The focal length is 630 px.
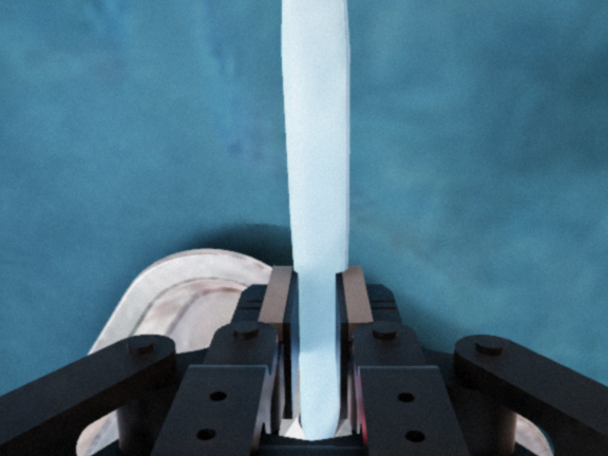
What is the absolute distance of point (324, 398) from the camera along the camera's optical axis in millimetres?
162

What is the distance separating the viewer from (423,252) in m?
0.230

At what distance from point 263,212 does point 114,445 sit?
0.392 feet

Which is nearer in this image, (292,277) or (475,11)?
(292,277)

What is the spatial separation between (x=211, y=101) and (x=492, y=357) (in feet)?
0.444

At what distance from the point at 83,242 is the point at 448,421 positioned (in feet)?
0.602

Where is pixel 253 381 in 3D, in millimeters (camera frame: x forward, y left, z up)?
(92, 7, -22)

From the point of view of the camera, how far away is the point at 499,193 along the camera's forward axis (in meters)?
0.219

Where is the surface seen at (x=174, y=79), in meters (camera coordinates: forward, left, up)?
(0.207, 0.042, 0.049)

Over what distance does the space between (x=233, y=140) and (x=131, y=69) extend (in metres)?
0.040

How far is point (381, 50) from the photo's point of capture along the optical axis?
0.200m

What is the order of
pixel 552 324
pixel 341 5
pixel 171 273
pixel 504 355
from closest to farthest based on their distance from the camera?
pixel 504 355, pixel 341 5, pixel 171 273, pixel 552 324

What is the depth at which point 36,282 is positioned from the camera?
0.794 feet

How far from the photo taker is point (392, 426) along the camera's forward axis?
0.080 meters

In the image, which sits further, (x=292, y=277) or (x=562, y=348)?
(x=562, y=348)

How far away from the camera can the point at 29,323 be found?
25.0 centimetres

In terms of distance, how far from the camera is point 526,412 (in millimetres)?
98

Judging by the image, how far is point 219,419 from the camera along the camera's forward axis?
8.2 centimetres

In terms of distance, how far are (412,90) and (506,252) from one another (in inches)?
2.76

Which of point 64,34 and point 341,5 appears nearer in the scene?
point 341,5

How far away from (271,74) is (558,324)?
0.143 meters

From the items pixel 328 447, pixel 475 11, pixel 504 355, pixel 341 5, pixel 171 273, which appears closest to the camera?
pixel 328 447

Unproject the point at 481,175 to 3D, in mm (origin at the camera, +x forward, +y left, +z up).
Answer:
(216, -61, 18)
